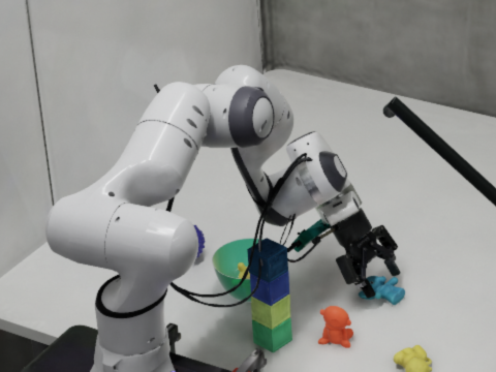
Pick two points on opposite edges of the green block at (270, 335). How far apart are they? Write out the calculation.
Real size: about 7.6 cm
Endpoints: (253, 337), (292, 333)
Size in pixels = sqrt((292 - 253)^2 + (337 - 333)^2) = 39 px
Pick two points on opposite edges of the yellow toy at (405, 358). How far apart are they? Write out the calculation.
Real size: about 6.7 cm
Endpoints: (393, 358), (428, 358)
Size in pixels = 428 - 393 = 35 px
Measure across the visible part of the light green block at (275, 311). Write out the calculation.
Real size: about 7.3 cm
Endpoints: (252, 313), (290, 311)
Size in pixels = sqrt((290 - 252)^2 + (313 - 311)^2) = 38 px
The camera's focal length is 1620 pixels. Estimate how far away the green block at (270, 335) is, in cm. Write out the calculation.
Depth = focal length * real size / size in pixels = 1620 * 7.6 / 39 = 315.7 cm
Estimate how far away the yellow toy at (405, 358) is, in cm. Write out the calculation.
Depth = focal length * real size / size in pixels = 1620 * 6.7 / 35 = 310.1 cm
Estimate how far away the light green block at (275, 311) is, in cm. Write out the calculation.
Depth = focal length * real size / size in pixels = 1620 * 7.3 / 38 = 311.2 cm
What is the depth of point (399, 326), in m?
3.19
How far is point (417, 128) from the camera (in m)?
2.46
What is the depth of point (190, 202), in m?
3.62
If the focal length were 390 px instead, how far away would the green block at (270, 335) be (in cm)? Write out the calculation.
Depth = focal length * real size / size in pixels = 390 * 7.6 / 39 = 76.0 cm
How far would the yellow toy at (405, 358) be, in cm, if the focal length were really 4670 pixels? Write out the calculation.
Depth = focal length * real size / size in pixels = 4670 * 6.7 / 35 = 894.0 cm
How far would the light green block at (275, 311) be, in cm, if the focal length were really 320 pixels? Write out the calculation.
Depth = focal length * real size / size in pixels = 320 * 7.3 / 38 = 61.5 cm
